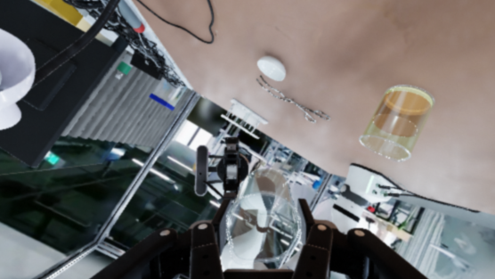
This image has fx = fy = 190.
longest extent of the clear empty glass beaker at x=270, y=213 ... 7.5 cm
gripper opening for the clear empty glass beaker at x=270, y=213 ... 5.0 cm
the white test tube rack at x=240, y=110 camera range ... 98.4 cm
greater camera distance (the clear empty glass beaker at x=270, y=213, the small white bowl) ... the small white bowl
estimated depth of the glass beaker at x=403, y=133 ... 26.5 cm
